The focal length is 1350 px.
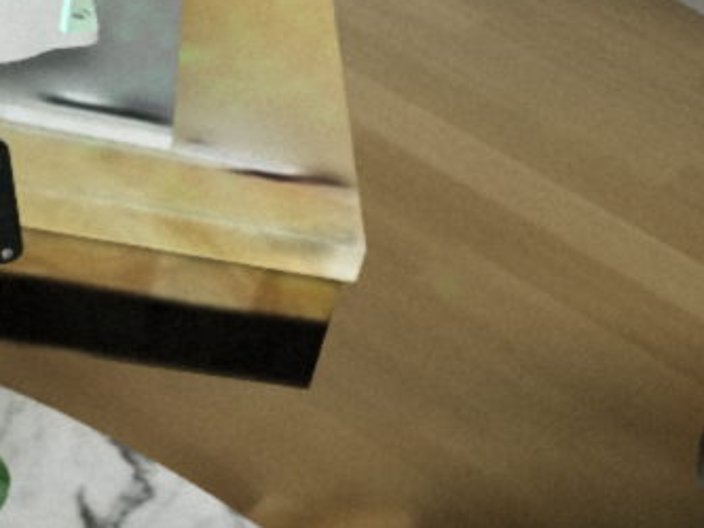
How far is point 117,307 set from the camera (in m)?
0.871

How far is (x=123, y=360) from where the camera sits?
89.6 centimetres

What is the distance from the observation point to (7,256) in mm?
592

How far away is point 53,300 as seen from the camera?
0.865 meters

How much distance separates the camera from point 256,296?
87.4cm

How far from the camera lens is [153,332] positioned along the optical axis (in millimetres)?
885
